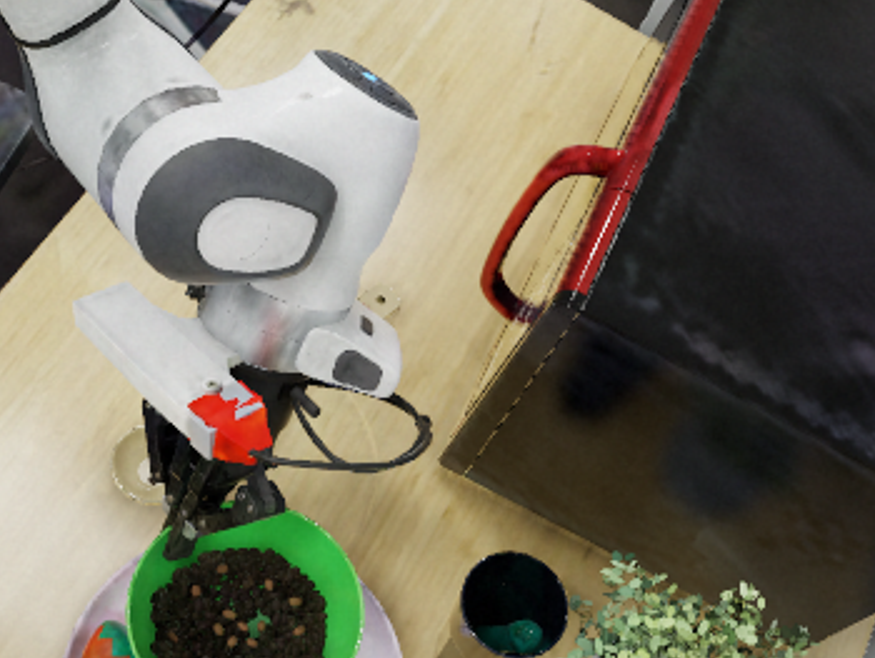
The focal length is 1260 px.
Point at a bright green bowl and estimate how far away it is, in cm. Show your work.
Pixel: (293, 551)
Edges: (130, 638), (364, 603)
Size in the image = √((364 − 130)² + (638 − 603)²) = 237 px
Physical size ≈ 15.8 cm
Distance from the camera = focal length × physical size ÷ size in the image = 1260 × 15.8 ÷ 237 = 84.0 cm
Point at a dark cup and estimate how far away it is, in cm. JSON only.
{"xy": [511, 574], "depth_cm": 90.3}
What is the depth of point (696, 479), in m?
0.884
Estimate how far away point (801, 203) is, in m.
0.864
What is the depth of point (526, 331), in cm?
84.1
